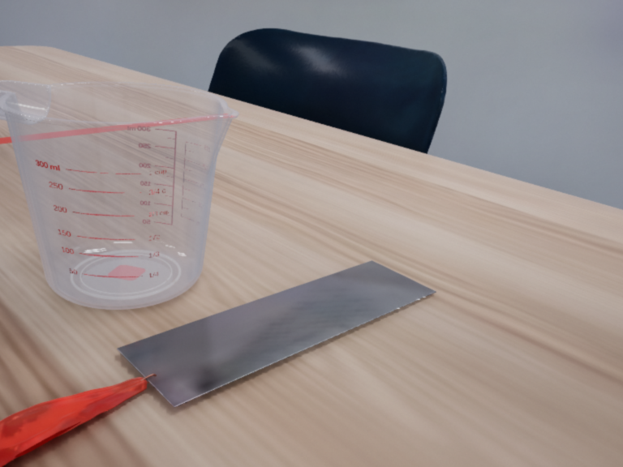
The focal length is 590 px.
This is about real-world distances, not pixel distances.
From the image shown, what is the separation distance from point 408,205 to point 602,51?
42.34 inches

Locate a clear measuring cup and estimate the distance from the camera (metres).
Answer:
(142,169), 0.229 metres

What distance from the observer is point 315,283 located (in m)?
0.30

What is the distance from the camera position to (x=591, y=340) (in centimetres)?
27.1

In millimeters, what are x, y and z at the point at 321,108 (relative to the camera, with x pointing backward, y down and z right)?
(-873, -185, 15)

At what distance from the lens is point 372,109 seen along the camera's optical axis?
79.6 centimetres

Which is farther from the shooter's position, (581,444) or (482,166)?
(482,166)

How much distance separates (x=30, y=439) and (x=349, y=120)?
704 mm

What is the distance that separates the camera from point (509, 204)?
44.1cm

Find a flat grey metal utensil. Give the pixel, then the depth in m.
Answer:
[290,312], 0.267 m

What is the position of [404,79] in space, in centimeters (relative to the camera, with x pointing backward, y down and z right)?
(-76.0, -19.7, 11.9)

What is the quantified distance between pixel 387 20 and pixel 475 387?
1185 millimetres

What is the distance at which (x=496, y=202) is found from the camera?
0.44 meters

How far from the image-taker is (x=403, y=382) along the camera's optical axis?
0.755 feet

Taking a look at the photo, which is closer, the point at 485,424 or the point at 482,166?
the point at 485,424

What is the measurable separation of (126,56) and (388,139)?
2.843 ft

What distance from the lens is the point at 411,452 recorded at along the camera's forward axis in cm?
19.5

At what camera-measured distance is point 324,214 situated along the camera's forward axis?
39.3 centimetres

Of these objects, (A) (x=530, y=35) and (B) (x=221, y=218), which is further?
(A) (x=530, y=35)
